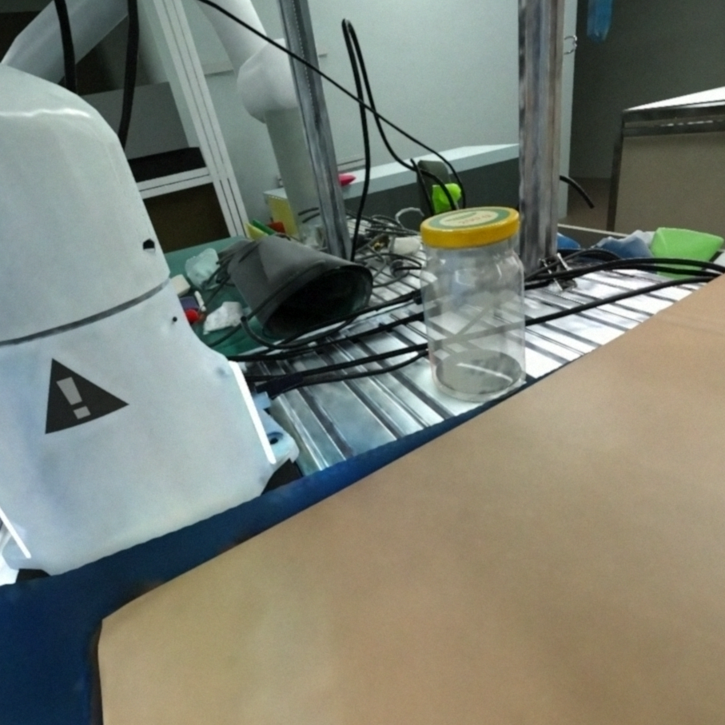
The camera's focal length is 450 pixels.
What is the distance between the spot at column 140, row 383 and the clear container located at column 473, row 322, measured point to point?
21.0 centimeters

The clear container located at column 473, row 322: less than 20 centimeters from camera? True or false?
false

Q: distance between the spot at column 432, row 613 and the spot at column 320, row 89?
59.8 centimeters

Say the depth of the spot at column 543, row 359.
38.4 centimeters

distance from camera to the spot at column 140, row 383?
22.3 centimeters

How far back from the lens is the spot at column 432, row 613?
19.1 centimeters

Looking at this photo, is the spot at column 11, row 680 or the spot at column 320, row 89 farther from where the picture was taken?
the spot at column 320, row 89

